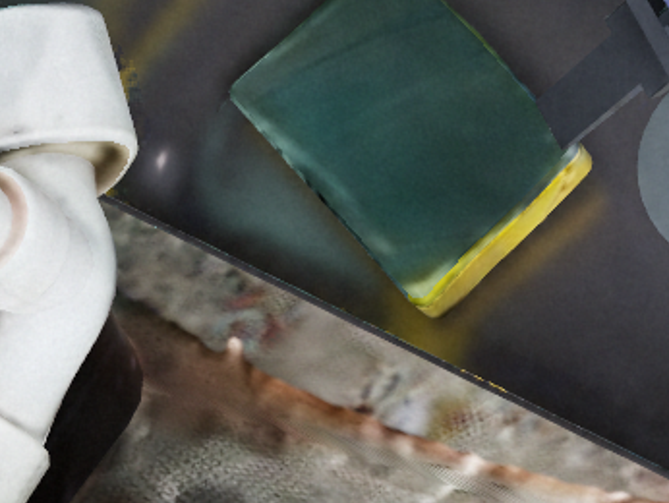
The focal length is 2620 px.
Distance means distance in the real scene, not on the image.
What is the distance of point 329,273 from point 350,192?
30 mm

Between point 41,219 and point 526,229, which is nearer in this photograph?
point 41,219

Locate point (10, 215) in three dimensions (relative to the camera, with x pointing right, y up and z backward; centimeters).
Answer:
(-7.0, 0.8, -57.1)

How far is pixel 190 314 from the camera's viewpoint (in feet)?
2.535

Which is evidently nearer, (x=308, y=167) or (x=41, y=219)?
(x=41, y=219)

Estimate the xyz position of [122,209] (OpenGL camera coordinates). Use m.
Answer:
(-0.064, 0.013, -0.791)

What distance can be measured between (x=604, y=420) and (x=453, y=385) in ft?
0.420

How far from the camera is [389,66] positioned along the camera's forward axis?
2.958ft

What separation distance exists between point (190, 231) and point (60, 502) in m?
0.190

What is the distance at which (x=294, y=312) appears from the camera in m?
0.765

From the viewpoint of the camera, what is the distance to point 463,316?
886 millimetres

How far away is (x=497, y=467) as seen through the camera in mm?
733

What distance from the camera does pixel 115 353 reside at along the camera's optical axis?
28.71 inches

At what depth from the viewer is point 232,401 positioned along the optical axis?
0.759 metres

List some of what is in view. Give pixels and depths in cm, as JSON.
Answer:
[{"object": "white pipe fitting", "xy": [14, 107], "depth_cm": 60.4}, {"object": "white tap", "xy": [49, 252], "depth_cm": 57.6}]

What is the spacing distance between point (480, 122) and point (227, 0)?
0.380 ft

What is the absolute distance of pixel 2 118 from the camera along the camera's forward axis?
60.3 centimetres
